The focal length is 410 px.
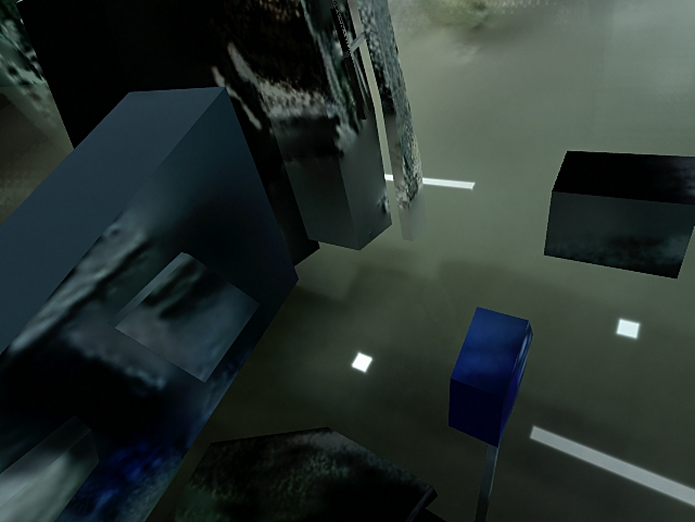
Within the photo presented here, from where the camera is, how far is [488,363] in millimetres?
461

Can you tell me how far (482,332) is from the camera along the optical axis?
0.482 meters

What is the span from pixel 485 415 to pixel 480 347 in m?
0.076

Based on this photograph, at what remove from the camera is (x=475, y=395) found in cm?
45.8

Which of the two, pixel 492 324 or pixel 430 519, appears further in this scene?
pixel 430 519

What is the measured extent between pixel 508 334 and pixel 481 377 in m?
0.059

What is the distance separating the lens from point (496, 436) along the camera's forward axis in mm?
465

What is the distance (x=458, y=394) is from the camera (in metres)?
0.472

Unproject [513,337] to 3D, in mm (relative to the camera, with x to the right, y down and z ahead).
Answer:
(188, 87, 465)

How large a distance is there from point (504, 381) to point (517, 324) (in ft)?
0.222

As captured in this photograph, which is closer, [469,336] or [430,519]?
[469,336]

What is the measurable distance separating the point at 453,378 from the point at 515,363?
70mm

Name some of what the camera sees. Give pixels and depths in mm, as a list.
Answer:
- blue box (493, 388): 445 mm

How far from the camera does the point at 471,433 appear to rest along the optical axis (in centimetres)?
48.6

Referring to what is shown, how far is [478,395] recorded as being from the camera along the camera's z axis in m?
0.455

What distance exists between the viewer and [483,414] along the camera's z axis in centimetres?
46.3

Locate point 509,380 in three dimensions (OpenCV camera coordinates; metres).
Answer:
(0.176, 0.129, 0.444)

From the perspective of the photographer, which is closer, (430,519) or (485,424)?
(485,424)
